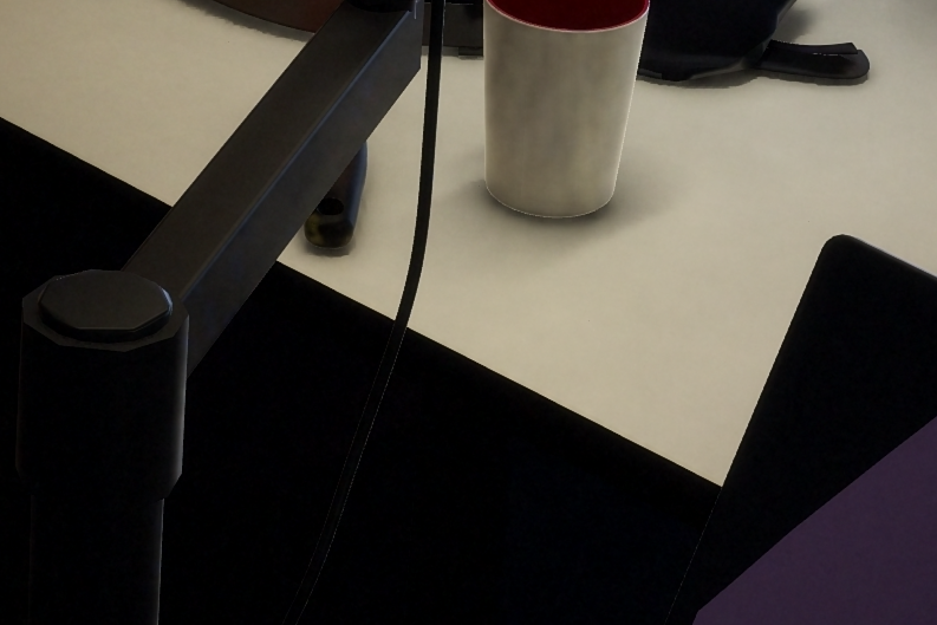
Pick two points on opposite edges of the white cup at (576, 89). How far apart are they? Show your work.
Real size ≈ 7.5 cm
Edges: (484, 89), (633, 89)
Apparent size = 633 - 484 = 149 px
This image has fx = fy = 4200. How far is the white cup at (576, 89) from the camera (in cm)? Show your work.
Distance from the camera = focal length · real size / apparent size = 4200 · 7.5 / 149 = 211.4 cm
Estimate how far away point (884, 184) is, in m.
2.204
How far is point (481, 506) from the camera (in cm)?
271.4
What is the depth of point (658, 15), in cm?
230.7
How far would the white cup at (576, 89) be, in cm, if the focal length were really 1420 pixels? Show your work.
Distance from the camera = focal length · real size / apparent size = 1420 · 7.5 / 149 = 71.5 cm
